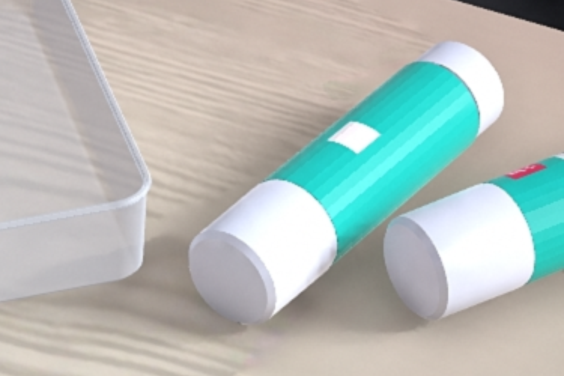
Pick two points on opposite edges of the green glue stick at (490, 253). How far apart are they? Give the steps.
True size ≈ 2.5 cm
Opposite edges: (466, 188), (506, 293)
Apparent size = √((506 − 466)² + (293 − 188)²) = 112 px
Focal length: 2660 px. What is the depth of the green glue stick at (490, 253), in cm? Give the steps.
Depth = focal length × true size / apparent size = 2660 × 2.5 / 112 = 59.4 cm
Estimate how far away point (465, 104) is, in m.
0.635
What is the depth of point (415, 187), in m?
0.626
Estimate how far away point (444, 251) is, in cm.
58.7
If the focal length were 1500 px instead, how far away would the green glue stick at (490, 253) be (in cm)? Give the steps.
Depth = focal length × true size / apparent size = 1500 × 2.5 / 112 = 33.5 cm
